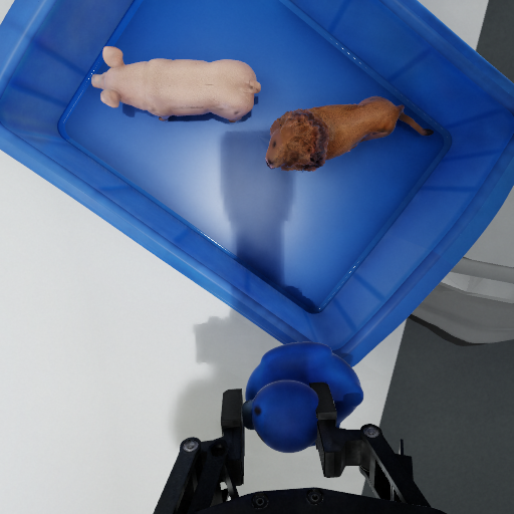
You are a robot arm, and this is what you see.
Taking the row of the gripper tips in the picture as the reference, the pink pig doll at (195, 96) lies above it.
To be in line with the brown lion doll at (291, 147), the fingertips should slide 1.1 cm right.
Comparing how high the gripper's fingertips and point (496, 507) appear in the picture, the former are higher.
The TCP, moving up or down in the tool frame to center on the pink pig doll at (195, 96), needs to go 12.4 cm up.
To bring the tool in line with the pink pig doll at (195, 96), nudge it left.
